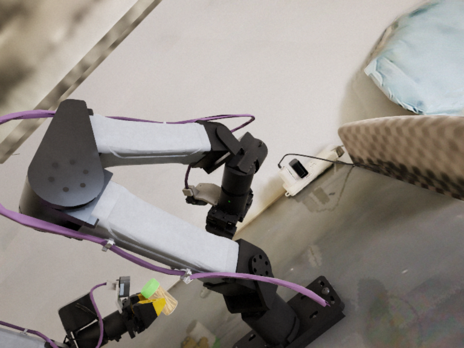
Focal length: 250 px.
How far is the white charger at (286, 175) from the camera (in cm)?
76.3
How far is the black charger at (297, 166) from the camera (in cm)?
78.6
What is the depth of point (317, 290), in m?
0.397
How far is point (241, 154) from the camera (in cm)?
48.1
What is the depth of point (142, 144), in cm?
33.9
